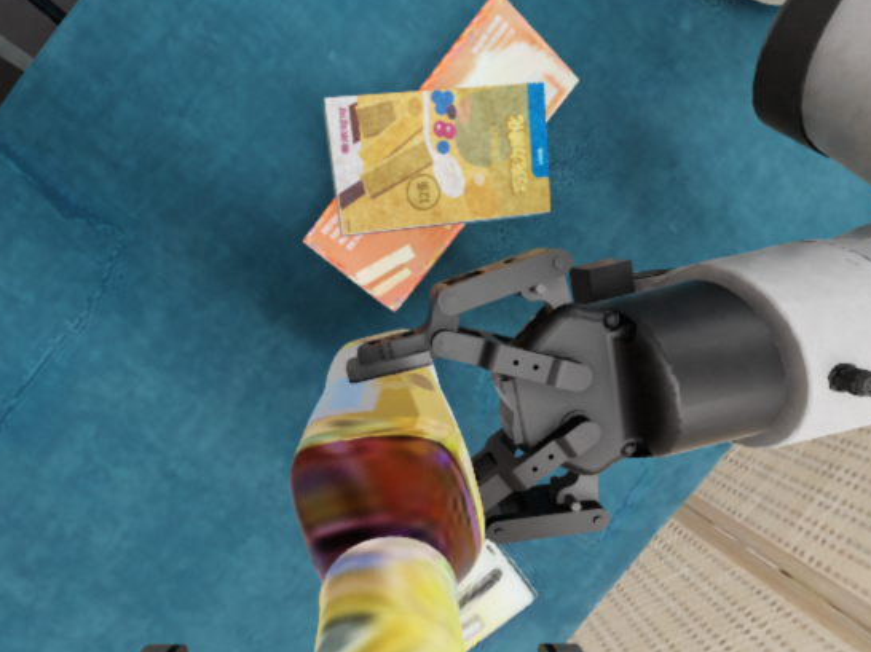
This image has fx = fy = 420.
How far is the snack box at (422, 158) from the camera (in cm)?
29.7
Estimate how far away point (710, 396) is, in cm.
16.0
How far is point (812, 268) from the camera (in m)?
0.17
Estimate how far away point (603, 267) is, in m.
0.24
